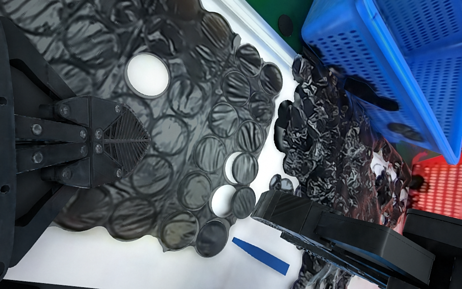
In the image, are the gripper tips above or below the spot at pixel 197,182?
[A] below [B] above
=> [B] above
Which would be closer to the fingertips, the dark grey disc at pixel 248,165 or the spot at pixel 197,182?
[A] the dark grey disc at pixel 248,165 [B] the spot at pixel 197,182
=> [B] the spot at pixel 197,182
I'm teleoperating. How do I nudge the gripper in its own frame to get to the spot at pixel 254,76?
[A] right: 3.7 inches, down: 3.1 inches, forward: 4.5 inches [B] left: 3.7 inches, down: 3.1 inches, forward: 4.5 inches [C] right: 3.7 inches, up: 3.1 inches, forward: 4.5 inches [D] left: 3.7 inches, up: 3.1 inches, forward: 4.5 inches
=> [C] right: 3.7 inches, up: 3.1 inches, forward: 4.5 inches
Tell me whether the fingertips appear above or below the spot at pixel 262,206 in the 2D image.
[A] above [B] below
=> [A] above
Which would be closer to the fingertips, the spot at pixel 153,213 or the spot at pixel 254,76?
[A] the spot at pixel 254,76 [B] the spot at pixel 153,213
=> [B] the spot at pixel 153,213
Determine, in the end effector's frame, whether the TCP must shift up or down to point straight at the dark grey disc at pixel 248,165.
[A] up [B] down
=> [B] down
